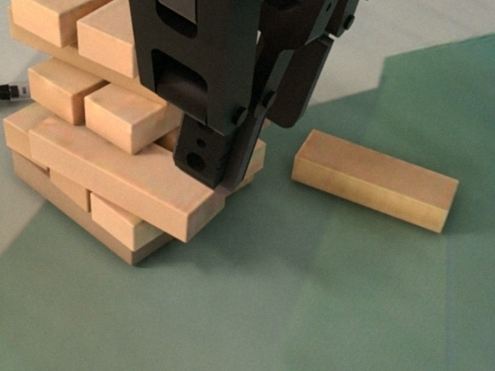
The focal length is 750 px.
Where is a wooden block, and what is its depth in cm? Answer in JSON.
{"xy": [358, 166], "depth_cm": 34.8}
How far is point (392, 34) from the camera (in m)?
0.477
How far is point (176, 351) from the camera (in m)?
0.276
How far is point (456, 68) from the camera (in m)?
0.459
